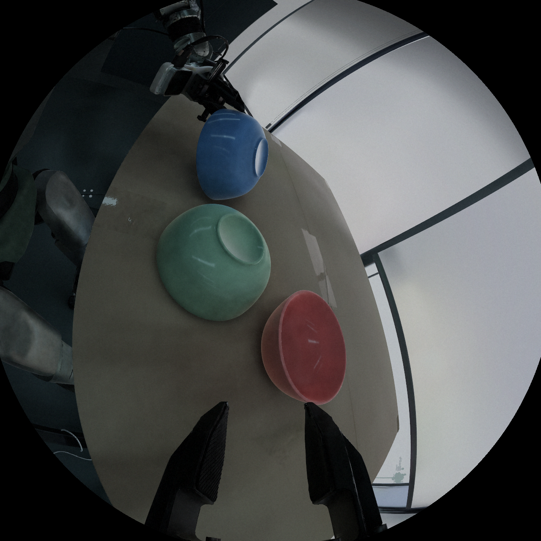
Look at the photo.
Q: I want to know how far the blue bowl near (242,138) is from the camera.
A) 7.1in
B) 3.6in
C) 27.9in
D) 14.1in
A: A)
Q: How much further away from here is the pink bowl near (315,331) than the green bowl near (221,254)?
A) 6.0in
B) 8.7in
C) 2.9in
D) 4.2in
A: D)
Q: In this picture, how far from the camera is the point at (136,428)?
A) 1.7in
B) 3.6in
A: B)
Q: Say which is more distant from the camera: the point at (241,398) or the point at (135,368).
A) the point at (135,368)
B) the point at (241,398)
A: B)
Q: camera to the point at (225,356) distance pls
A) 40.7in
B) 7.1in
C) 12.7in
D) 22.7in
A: B)
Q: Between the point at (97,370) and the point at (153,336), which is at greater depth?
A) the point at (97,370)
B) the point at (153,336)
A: B)
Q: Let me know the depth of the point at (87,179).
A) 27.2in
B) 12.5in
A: A)
